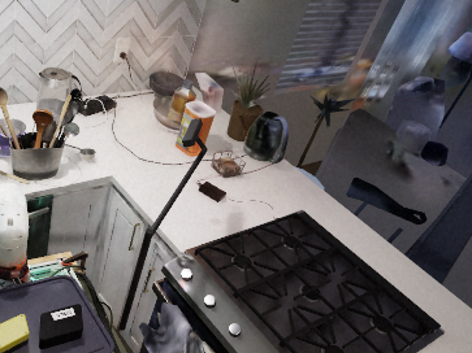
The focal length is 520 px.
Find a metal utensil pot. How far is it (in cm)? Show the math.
Location: (25, 161)
Endpoints: (10, 151), (59, 163)
Span in the image = √((59 − 10)² + (163 − 151)²) = 50 px
Actual span ≈ 19.5 cm
Distance from the camera = focal length × actual span / span in the image = 520 × 19.5 / 50 = 202.8 cm
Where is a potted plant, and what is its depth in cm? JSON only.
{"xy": [252, 110], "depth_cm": 265.6}
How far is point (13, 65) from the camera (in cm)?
235.7
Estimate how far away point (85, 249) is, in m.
2.500
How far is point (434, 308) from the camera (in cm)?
208.2
